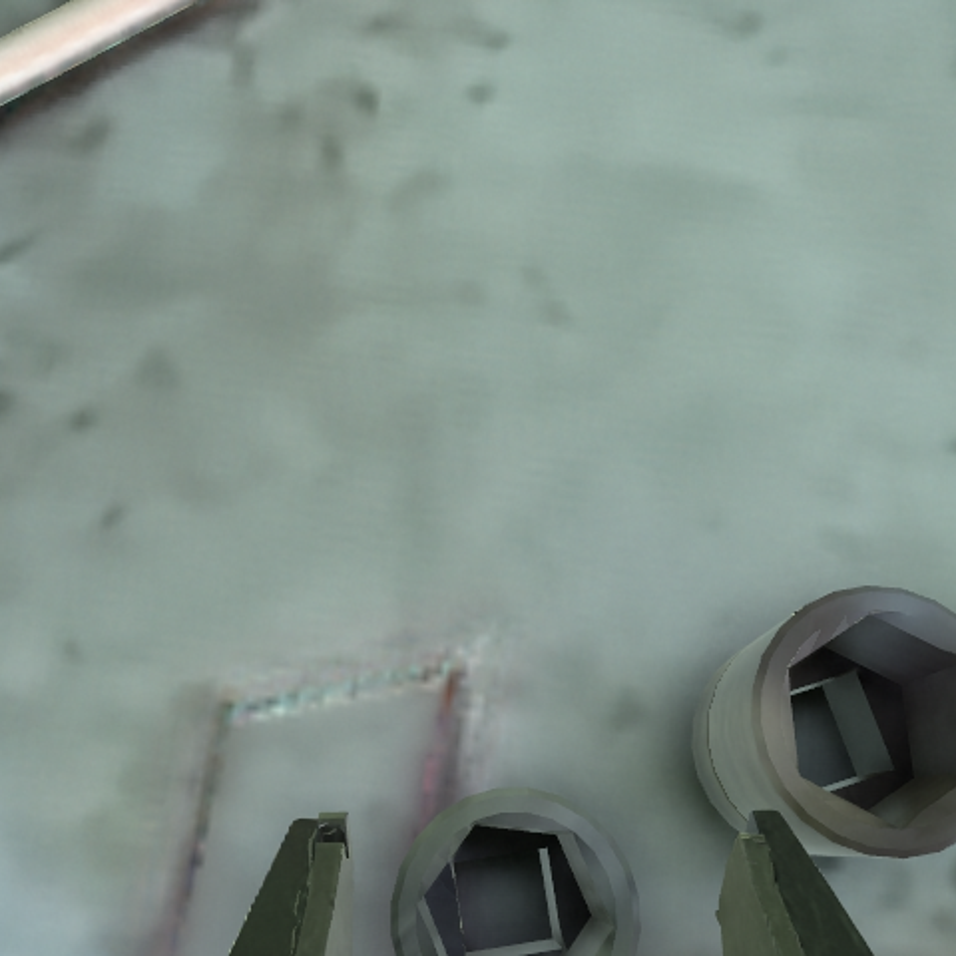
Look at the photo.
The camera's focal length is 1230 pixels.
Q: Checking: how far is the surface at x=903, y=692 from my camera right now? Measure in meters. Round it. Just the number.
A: 0.15
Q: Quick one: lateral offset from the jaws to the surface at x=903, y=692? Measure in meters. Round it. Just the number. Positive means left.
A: -0.05
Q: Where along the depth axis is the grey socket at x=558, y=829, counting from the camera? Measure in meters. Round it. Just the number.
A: 0.13
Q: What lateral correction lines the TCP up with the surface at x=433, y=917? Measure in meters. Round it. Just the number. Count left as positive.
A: 0.01
